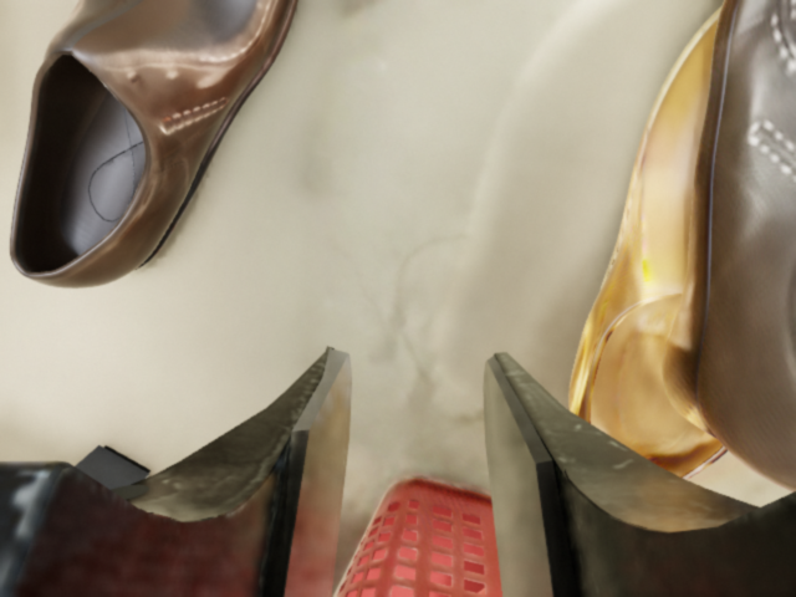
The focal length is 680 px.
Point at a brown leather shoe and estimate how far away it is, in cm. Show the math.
Location: (203, 64)
Endpoints: (40, 66), (208, 166)
Span in pixels = sqrt((208 - 40)**2 + (166 - 66)**2) = 196 px
Physical span ~ 10.0 cm
Distance = focal length * physical span / span in pixels = 680 * 10.0 / 196 = 34.7 cm
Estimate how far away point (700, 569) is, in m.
0.04
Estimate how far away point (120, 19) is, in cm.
31.7
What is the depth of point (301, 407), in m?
0.11
